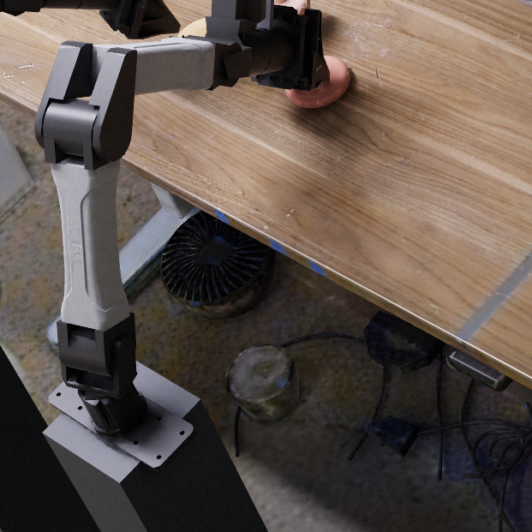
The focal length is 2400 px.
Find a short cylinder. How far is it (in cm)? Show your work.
Pixel: (262, 382)
Opposite edges: (247, 348), (282, 417)
Span in pixels = sqrt((282 - 247)^2 + (417 - 348)^2) = 77 px
Actual span ≈ 12.6 cm
Depth = focal length * actual span / span in pixels = 2400 * 12.6 / 77 = 392.7 cm
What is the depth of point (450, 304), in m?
2.780
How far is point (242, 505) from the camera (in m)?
2.939
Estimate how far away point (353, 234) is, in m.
2.902
